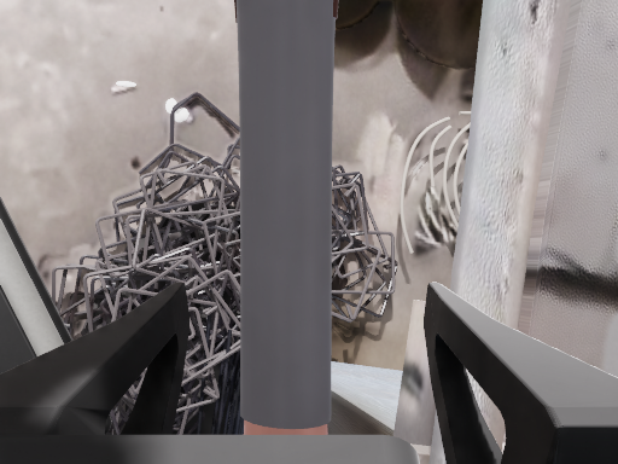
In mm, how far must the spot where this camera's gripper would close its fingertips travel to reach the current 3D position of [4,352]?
954

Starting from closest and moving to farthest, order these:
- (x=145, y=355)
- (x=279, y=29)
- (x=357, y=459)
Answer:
(x=357, y=459), (x=145, y=355), (x=279, y=29)

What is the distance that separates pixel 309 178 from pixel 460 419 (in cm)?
6.8

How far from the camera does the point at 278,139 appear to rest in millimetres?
154

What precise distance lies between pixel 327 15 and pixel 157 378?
99 millimetres

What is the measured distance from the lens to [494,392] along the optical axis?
11.1cm

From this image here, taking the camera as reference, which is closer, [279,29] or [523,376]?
[523,376]

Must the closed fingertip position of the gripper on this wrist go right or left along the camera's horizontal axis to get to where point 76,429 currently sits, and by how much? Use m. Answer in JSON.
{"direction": "left", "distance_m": 0.035}

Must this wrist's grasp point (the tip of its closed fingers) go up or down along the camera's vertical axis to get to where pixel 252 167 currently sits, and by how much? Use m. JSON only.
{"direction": "up", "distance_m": 0.035}

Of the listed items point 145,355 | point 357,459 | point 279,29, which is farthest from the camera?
point 279,29

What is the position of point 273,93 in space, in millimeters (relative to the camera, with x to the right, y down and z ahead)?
(-9, -34, 153)

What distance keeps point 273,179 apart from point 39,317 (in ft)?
3.178

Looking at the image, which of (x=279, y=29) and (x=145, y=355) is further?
(x=279, y=29)

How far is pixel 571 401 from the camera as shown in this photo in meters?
0.090

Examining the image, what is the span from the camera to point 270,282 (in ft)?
0.519

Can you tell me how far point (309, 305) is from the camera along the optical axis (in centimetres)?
15.8

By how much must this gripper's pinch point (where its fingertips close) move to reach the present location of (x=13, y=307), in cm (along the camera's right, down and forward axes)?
(-47.3, 10.2, 82.0)

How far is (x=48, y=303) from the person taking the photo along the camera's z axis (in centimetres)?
108.8

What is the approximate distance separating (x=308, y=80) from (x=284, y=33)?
13 millimetres

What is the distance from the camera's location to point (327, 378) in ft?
0.537

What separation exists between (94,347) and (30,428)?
0.028m

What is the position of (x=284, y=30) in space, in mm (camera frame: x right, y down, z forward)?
(-6, -49, 150)

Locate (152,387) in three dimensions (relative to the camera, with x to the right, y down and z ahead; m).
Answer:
(-0.037, 0.037, 0.147)

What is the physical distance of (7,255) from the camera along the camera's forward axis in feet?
3.274

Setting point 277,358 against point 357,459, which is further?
point 277,358

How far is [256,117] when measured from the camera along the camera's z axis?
0.155m

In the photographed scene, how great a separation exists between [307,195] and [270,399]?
54mm
